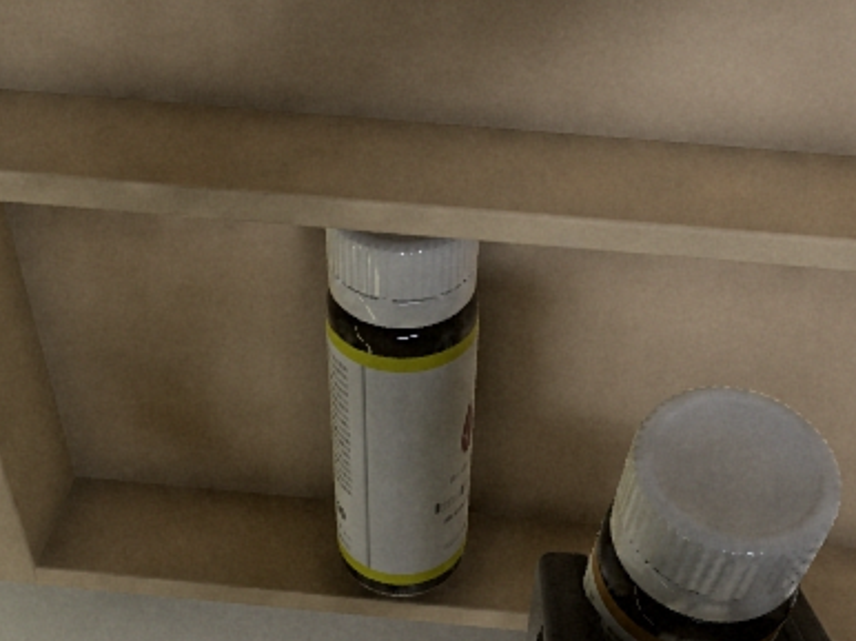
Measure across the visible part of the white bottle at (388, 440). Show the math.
Actual size ≈ 2.3 cm
Edge pixels: (332, 440), (472, 440)
Size in the image = 472 - 332 = 140 px
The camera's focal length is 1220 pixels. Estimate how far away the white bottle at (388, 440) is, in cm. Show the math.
Distance = focal length * actual size / size in the image = 1220 * 2.3 / 140 = 20.0 cm
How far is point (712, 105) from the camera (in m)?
0.176
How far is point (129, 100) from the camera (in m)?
0.182
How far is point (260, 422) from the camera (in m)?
0.228
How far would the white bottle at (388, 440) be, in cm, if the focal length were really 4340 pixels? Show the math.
Distance = focal length * actual size / size in the image = 4340 * 2.3 / 140 = 71.3 cm
